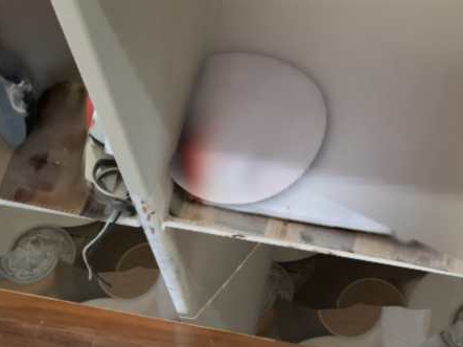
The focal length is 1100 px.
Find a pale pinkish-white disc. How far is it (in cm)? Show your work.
Pixel: (268, 124)
Opposite edges: (187, 113), (316, 152)
Apparent size = sqrt((316 - 187)^2 + (152 - 113)^2) = 135 px
Actual size: about 11.6 cm
Depth = focal length * actual size / apparent size = 1100 * 11.6 / 135 = 94.5 cm
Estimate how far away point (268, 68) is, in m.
0.95
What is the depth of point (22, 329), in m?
1.10
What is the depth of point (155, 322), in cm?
110.0
